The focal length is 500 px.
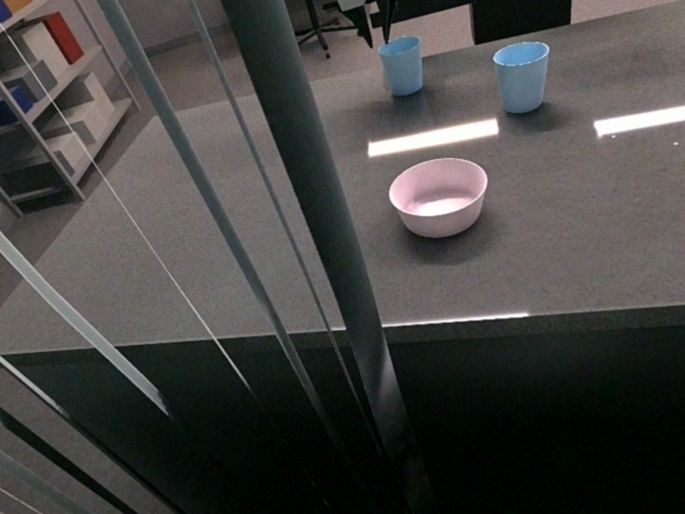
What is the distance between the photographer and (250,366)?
26.32 inches

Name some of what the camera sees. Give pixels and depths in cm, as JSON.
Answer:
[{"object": "blue cup", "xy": [526, 84], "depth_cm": 76.2}, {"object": "pink bowl", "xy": [446, 198], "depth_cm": 68.5}]

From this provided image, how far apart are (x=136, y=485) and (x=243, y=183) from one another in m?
1.03

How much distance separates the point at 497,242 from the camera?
603mm

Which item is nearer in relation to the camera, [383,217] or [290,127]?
[290,127]

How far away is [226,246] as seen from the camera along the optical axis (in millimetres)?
744

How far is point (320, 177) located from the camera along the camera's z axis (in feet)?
1.17

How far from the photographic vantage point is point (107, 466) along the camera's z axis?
147.6 centimetres

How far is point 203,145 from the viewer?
40.66 inches

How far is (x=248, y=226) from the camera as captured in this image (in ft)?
2.52

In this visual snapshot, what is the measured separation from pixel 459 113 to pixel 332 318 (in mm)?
468

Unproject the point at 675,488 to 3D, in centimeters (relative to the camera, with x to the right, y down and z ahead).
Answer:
(50.5, 35.2, 76.3)

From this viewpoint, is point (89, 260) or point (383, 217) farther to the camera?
point (89, 260)

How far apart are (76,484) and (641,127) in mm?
1655

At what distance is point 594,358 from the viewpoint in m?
0.58

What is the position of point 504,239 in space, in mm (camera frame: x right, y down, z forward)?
(194, -21, 604)

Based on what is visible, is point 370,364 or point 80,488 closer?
point 370,364

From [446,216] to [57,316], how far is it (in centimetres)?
57.1
